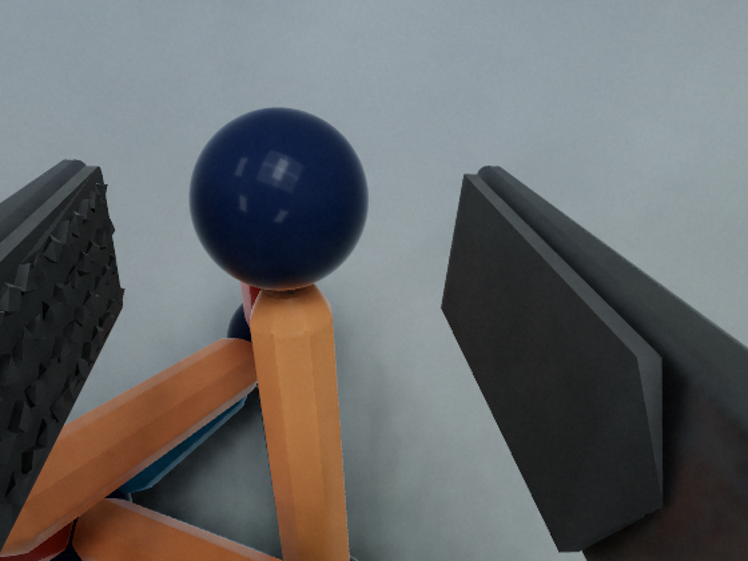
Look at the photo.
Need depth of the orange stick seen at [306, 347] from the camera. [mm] 109 mm
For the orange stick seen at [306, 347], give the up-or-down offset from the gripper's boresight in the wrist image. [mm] 26 mm down
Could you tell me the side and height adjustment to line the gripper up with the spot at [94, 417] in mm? 44 mm to the left / 48 mm down
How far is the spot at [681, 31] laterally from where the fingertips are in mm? 166 mm to the right
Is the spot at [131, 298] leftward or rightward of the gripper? Left
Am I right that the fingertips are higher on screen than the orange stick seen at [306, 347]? Yes
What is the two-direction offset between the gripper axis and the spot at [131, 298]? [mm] 60 mm to the left / 68 mm down
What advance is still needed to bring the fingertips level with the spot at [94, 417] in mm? 12 mm
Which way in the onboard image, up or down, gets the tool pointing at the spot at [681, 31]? Up
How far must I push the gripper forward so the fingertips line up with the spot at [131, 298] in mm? 102 mm
